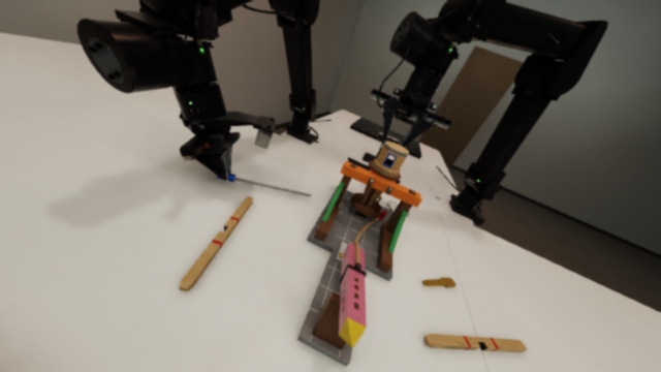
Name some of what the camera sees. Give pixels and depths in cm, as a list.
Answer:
- beam (382, 182): 32.4 cm
- bar (441, 340): 24.6 cm
- metal rod (231, 179): 35.7 cm
- wooden tower (388, 148): 32.5 cm
- wooden peg (447, 280): 34.2 cm

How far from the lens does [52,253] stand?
0.648 ft

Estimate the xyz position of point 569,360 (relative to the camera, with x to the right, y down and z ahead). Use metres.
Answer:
(0.362, 0.263, 0.298)

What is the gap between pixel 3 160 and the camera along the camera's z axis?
261 millimetres

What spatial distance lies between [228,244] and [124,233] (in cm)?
11.6

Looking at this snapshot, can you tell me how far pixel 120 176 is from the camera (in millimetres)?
303

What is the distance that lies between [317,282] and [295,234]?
0.087 meters

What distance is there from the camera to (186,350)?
0.173 m

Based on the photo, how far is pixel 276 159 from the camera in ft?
1.671

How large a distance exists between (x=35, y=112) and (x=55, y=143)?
126 mm

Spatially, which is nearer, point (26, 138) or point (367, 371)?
point (367, 371)

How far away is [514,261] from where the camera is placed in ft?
1.581

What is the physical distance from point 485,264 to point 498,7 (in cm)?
47.7

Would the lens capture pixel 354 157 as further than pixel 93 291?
Yes

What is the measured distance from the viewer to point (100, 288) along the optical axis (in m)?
0.188

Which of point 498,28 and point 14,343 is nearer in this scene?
point 14,343

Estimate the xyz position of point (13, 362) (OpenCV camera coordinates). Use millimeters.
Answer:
(-225, 125, 140)

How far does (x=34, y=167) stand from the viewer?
268 millimetres
